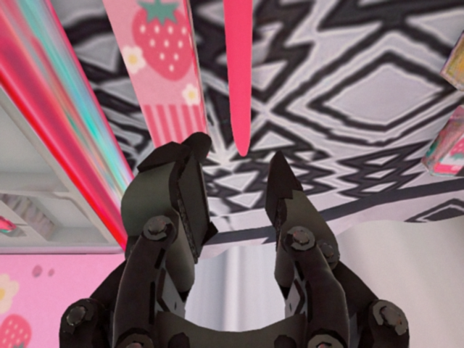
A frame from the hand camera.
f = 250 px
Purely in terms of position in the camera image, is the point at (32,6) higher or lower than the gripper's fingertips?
Higher.

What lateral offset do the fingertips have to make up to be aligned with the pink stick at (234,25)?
0.4 cm left.

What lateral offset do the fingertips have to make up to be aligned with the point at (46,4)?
10.8 cm left.

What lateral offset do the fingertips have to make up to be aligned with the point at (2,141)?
15.8 cm left.

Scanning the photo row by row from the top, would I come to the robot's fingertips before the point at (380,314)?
Yes.

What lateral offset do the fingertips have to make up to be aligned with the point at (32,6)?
10.8 cm left.

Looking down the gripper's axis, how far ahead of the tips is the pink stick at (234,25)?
Approximately 5.8 cm.

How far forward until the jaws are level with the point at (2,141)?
Approximately 3.5 cm.

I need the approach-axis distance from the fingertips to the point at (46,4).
Approximately 6.8 cm.

